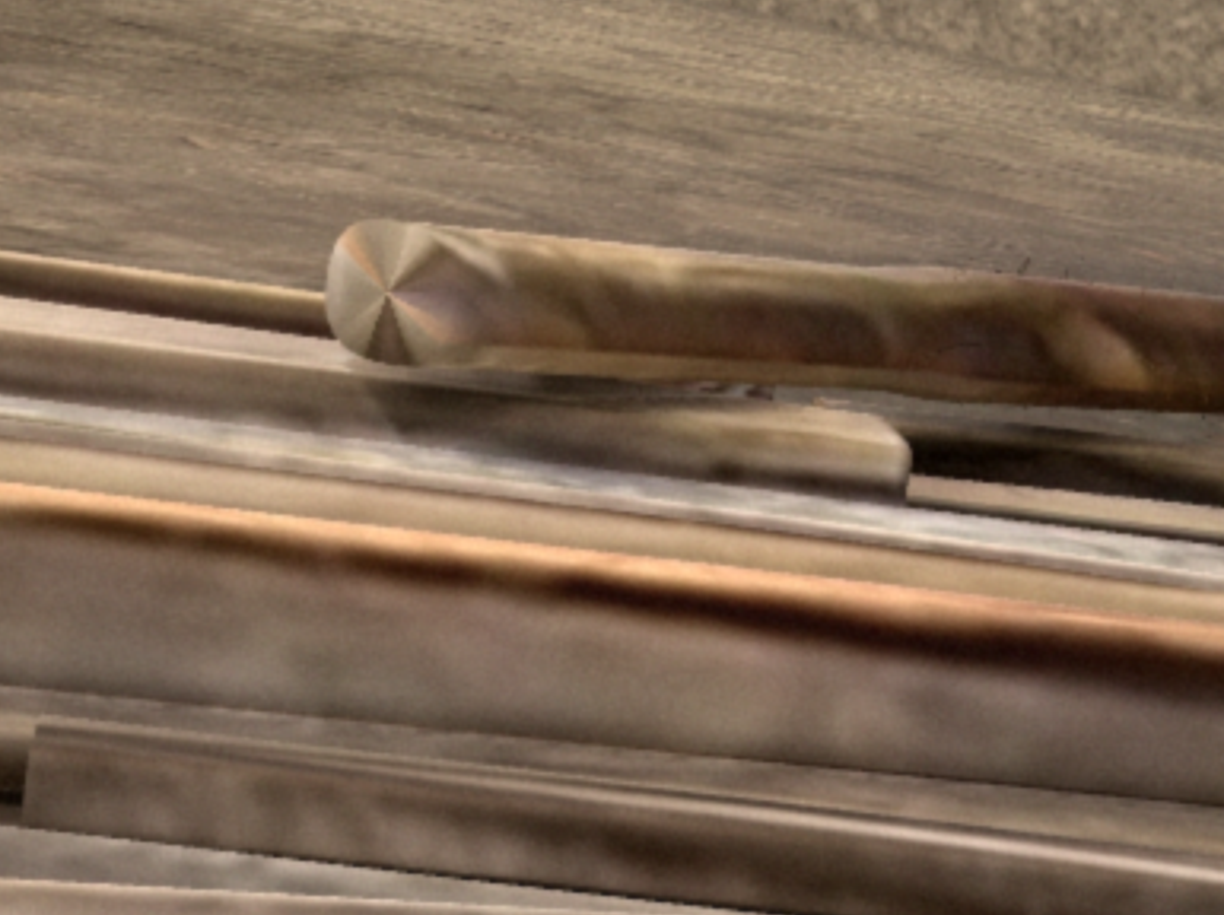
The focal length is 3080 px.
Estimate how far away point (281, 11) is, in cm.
126.8
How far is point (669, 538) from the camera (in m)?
0.276
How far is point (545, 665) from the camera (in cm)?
26.2
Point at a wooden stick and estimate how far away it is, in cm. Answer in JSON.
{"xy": [1031, 341], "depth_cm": 41.7}
